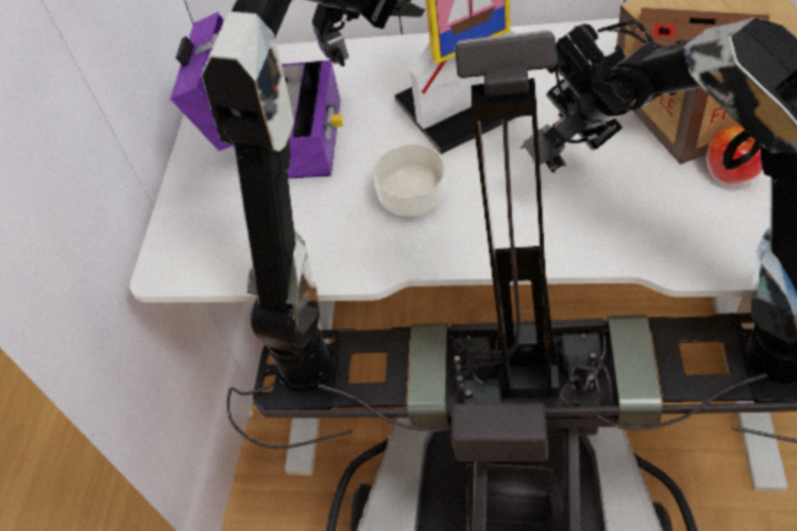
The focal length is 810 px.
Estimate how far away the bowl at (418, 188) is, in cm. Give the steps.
True size ~ 11.7 cm
Edge pixels: (373, 179), (445, 179)
Apparent size = 445 - 373 = 72 px
Depth = focal length * true size / apparent size = 810 * 11.7 / 72 = 131.6 cm
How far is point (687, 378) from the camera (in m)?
1.091
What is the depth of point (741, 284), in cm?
107.8
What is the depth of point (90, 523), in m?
1.801
